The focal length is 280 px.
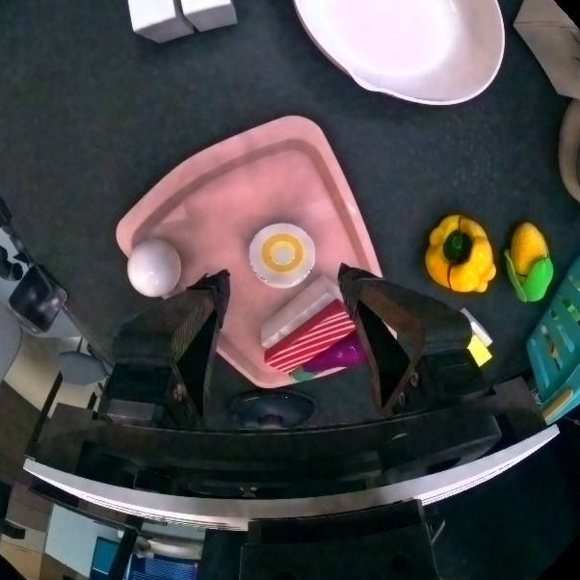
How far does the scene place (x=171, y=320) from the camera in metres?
0.08

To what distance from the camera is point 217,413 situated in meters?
0.34

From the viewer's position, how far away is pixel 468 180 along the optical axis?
16.2 centimetres

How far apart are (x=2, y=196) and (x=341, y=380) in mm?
384

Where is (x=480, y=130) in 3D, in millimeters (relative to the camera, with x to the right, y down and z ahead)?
(136, -108, 138)

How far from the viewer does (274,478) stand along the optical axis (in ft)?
0.23

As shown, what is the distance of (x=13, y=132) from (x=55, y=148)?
4.9cm

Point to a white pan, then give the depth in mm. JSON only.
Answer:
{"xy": [397, 13], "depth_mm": 91}

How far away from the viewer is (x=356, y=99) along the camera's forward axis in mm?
129

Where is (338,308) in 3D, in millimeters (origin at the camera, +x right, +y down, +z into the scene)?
(32, 12, 177)

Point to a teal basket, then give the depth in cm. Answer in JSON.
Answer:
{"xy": [559, 397], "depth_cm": 20.1}

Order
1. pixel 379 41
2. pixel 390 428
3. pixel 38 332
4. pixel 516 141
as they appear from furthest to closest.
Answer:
pixel 38 332 → pixel 516 141 → pixel 379 41 → pixel 390 428

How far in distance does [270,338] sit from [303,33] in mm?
206

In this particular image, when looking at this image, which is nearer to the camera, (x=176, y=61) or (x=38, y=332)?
(x=176, y=61)

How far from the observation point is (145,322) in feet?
0.25

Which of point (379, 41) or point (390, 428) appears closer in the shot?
point (390, 428)

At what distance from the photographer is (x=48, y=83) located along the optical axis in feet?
0.29

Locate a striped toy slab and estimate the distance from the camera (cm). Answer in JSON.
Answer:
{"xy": [287, 359], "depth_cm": 20.6}

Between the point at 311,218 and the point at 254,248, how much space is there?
4.3 centimetres

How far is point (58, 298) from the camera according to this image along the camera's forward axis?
182mm
